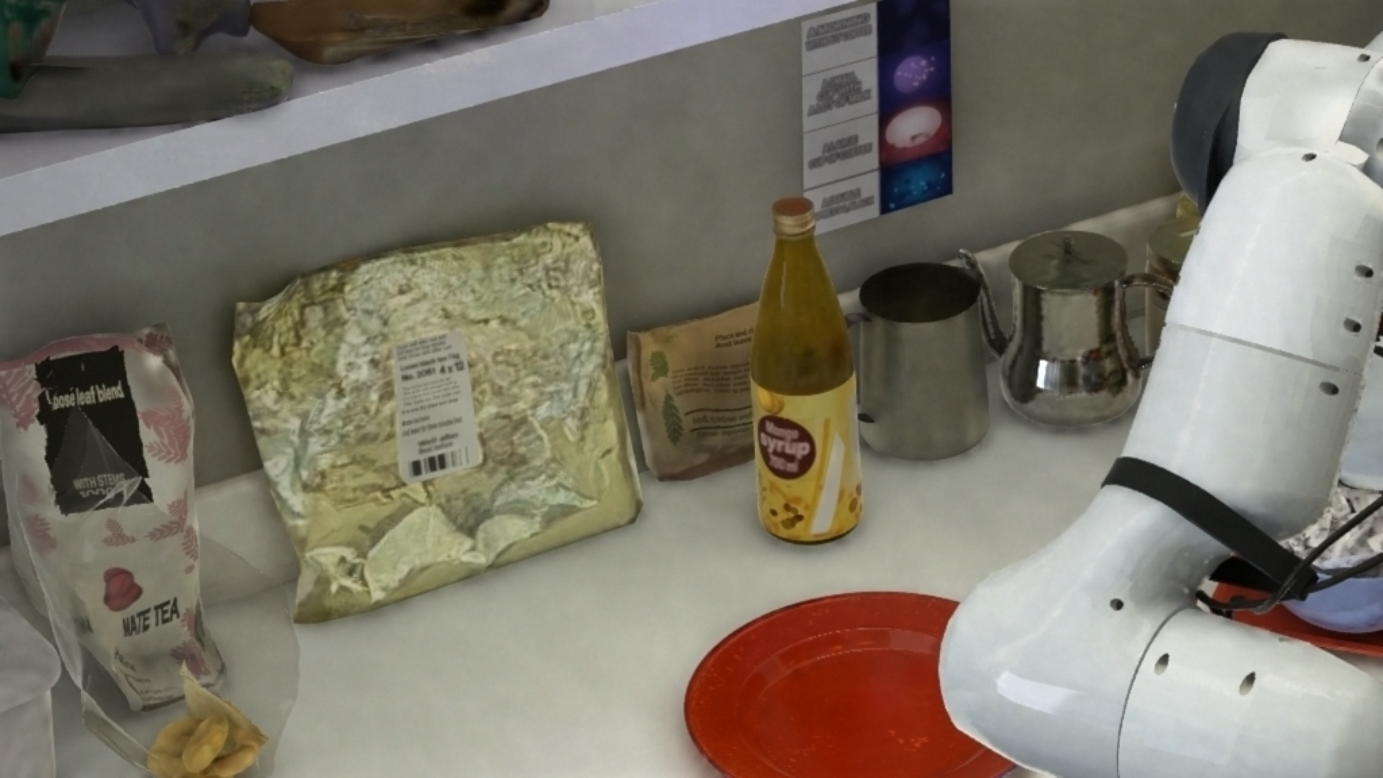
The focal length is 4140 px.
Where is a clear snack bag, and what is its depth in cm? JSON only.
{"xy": [173, 663], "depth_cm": 280.4}
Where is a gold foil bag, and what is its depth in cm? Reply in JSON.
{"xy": [500, 418], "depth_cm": 303.9}
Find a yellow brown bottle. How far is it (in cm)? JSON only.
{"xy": [805, 439], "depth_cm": 301.9}
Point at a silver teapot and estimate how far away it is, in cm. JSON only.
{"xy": [1059, 355], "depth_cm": 316.0}
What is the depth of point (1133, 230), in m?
3.28
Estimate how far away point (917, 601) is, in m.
2.97
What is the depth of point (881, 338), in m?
3.12
